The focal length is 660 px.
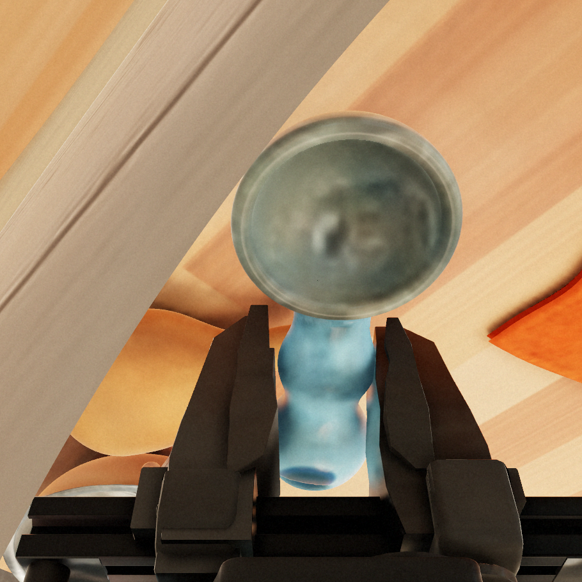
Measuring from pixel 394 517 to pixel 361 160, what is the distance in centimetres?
5.7

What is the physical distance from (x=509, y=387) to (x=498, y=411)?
0.012m

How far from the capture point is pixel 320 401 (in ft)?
0.402

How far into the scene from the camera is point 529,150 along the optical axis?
0.554 feet

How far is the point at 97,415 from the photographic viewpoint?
7.44 inches

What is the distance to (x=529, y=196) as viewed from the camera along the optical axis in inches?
6.98

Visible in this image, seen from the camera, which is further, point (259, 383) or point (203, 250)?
point (203, 250)

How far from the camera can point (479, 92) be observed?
160mm

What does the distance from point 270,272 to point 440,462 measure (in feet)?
0.132

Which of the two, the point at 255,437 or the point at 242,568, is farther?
the point at 255,437

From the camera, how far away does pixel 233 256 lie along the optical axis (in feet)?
0.626

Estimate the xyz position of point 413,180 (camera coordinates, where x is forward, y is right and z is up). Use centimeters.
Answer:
(10.7, 2.0, 1.8)

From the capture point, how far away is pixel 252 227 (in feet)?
0.344

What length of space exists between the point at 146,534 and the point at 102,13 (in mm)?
113

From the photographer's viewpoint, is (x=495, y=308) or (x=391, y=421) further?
(x=495, y=308)

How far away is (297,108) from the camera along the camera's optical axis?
0.534 ft

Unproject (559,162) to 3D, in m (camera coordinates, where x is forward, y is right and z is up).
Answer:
(0.171, 0.069, 0.033)
